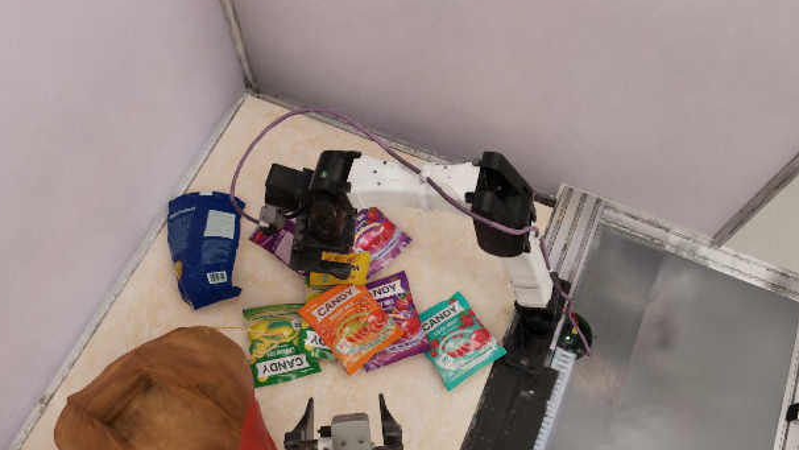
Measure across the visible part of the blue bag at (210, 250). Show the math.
Real span: about 13.6 cm
Opposite edges: (170, 251), (237, 250)
Span in the image = sqrt((237 - 170)^2 + (251 - 250)^2) = 67 px
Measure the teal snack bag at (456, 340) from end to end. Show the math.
Real span: about 15.1 cm
Opposite edges: (433, 306), (477, 371)
Span in the image = sqrt((477 - 433)^2 + (371 - 306)^2) = 78 px
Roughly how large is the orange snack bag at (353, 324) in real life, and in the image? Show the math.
Real span: about 15.0 cm
Opposite edges: (326, 291), (375, 352)
Span in the image = sqrt((375 - 326)^2 + (352 - 291)^2) = 78 px
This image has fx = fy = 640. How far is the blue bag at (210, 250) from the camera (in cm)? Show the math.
Depth = focal length * real span / span in the image = 640 * 13.6 / 67 = 129.9 cm
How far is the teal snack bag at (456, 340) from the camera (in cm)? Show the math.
Depth = focal length * real span / span in the image = 640 * 15.1 / 78 = 123.9 cm
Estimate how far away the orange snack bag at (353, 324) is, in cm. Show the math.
Depth = focal length * real span / span in the image = 640 * 15.0 / 78 = 123.1 cm
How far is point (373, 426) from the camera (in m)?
1.146
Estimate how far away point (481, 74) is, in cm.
116.0
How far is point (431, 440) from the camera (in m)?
1.137
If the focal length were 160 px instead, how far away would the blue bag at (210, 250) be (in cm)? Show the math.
Depth = focal length * real span / span in the image = 160 * 13.6 / 67 = 32.5 cm
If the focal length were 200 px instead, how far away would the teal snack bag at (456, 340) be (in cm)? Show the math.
Depth = focal length * real span / span in the image = 200 * 15.1 / 78 = 38.7 cm
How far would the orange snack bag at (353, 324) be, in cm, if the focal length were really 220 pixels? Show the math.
Depth = focal length * real span / span in the image = 220 * 15.0 / 78 = 42.3 cm
